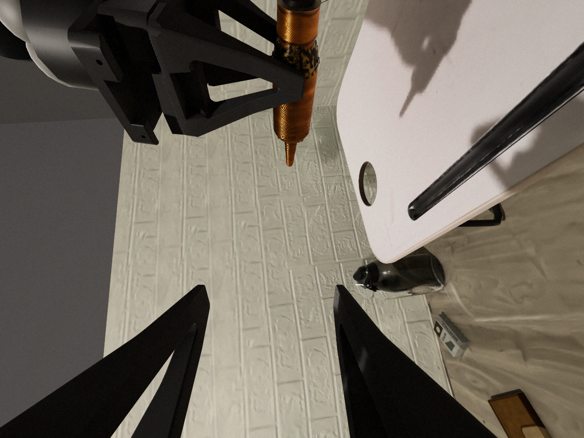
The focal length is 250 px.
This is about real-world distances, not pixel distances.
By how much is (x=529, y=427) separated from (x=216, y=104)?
0.744 m

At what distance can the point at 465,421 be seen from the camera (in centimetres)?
4.7

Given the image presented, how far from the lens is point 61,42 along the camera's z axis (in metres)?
0.131

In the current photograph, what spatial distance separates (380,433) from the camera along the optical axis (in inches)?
3.09

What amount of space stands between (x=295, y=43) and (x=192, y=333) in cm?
14.8

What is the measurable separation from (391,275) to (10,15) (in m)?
0.711

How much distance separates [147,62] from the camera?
0.151 meters

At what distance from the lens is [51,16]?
0.415ft

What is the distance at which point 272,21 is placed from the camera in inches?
5.93

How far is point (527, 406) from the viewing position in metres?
0.472

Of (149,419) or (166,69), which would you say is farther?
(166,69)

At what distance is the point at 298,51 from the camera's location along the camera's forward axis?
13.7 cm

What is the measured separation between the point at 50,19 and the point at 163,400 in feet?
0.608

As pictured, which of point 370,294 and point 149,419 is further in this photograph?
point 370,294

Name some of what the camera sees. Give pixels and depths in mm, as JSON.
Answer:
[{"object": "brown wallet", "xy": [525, 425], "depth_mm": 474}, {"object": "cigarette pack", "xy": [455, 338], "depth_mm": 628}, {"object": "dark water bottle", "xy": [412, 273], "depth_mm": 662}]

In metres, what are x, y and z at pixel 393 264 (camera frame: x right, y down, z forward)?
(0.275, 0.124, 0.676)

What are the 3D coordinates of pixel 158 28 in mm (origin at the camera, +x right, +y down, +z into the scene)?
(-59, -84, 110)

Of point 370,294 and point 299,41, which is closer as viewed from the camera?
point 299,41
